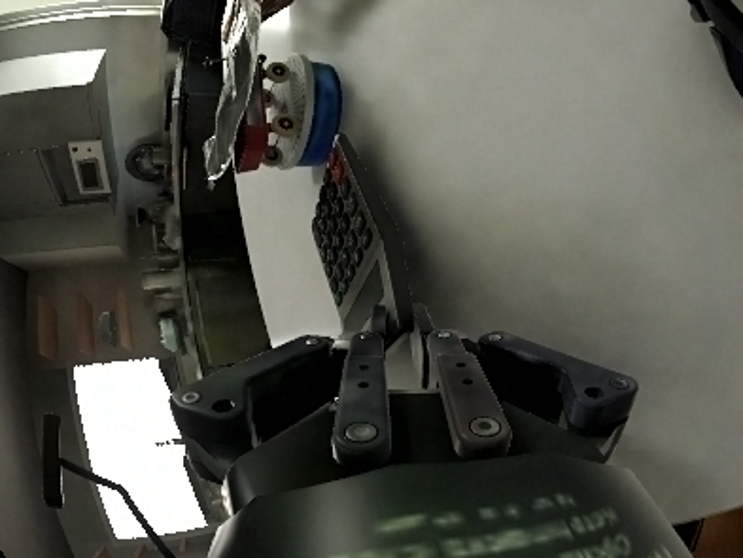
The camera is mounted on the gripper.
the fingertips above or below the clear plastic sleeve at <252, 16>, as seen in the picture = below
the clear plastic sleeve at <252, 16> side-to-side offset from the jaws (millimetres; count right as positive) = -80
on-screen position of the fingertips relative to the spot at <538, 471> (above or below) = above
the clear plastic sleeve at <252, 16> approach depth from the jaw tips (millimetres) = 11
